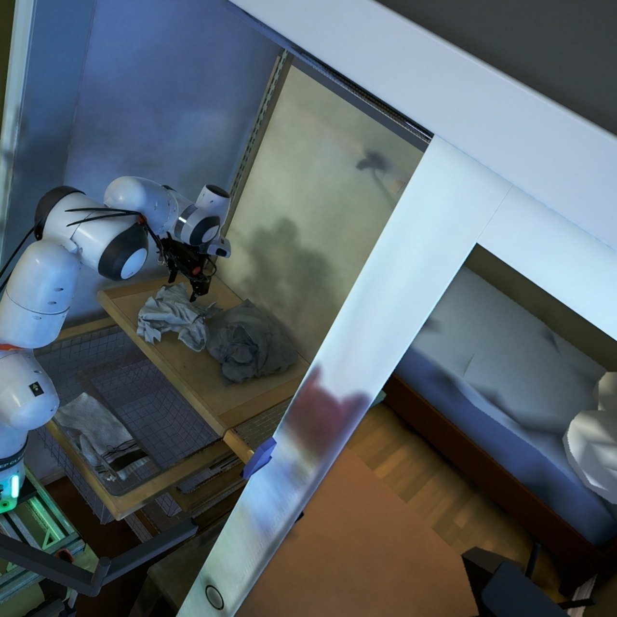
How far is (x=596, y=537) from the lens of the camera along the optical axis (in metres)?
0.672

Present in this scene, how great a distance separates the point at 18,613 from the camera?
1145 mm

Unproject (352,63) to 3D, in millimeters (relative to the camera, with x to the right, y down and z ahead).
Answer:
(52, -290, 672)

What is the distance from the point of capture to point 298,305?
1.859 meters

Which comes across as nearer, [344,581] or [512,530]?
[512,530]

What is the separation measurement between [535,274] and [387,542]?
0.481 meters

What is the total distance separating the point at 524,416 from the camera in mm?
692

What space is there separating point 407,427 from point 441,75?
0.460m

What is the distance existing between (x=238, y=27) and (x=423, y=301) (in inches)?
44.26

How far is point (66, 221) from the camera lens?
1.010m

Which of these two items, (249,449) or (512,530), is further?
(249,449)

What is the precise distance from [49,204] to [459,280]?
737 millimetres

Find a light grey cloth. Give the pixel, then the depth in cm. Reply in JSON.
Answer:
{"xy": [178, 316], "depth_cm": 159.7}

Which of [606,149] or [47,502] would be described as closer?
[606,149]

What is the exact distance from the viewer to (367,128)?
1.565m

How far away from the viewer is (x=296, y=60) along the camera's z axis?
5.425 ft

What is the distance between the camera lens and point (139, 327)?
63.68 inches

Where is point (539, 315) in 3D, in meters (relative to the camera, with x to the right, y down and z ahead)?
(0.265, 0.008, 0.654)
